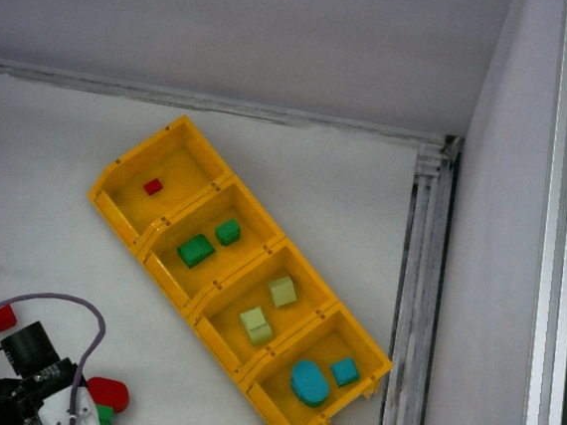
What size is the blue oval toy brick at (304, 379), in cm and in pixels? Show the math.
Physical size: about 6.7 cm
Edges: (295, 364), (321, 405)
Apparent size = sqrt((321 - 295)^2 + (405 - 364)^2) = 49 px
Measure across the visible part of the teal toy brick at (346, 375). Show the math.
Physical size: about 3.6 cm
Edges: (340, 361), (350, 384)
Apparent size = sqrt((350 - 340)^2 + (384 - 361)^2) = 25 px
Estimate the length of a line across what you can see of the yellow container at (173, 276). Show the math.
Physical size: about 18.8 cm
Edges: (157, 285), (258, 202)
Apparent size = sqrt((258 - 157)^2 + (285 - 202)^2) = 131 px
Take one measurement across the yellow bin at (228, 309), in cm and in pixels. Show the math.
Physical size: about 18.8 cm
Edges: (208, 350), (311, 265)
Apparent size = sqrt((311 - 208)^2 + (350 - 265)^2) = 134 px
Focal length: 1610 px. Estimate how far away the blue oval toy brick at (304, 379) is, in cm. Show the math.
Depth = focal length * physical size / apparent size = 1610 * 6.7 / 49 = 220.1 cm
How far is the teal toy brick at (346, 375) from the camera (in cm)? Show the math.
Depth = focal length * physical size / apparent size = 1610 * 3.6 / 25 = 231.8 cm
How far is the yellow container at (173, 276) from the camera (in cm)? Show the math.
Depth = focal length * physical size / apparent size = 1610 * 18.8 / 131 = 231.1 cm
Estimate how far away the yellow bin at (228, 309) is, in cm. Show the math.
Depth = focal length * physical size / apparent size = 1610 * 18.8 / 134 = 225.9 cm
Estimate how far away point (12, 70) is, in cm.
249.9
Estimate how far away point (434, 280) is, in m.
2.422
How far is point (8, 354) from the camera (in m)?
2.012
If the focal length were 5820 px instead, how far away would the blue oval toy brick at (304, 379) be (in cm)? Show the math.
Depth = focal length * physical size / apparent size = 5820 * 6.7 / 49 = 795.8 cm
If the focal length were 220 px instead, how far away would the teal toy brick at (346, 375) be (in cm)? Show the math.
Depth = focal length * physical size / apparent size = 220 * 3.6 / 25 = 31.7 cm
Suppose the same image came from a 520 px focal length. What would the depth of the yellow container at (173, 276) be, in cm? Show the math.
Depth = focal length * physical size / apparent size = 520 * 18.8 / 131 = 74.6 cm
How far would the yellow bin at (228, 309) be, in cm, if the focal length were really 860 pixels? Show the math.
Depth = focal length * physical size / apparent size = 860 * 18.8 / 134 = 120.7 cm
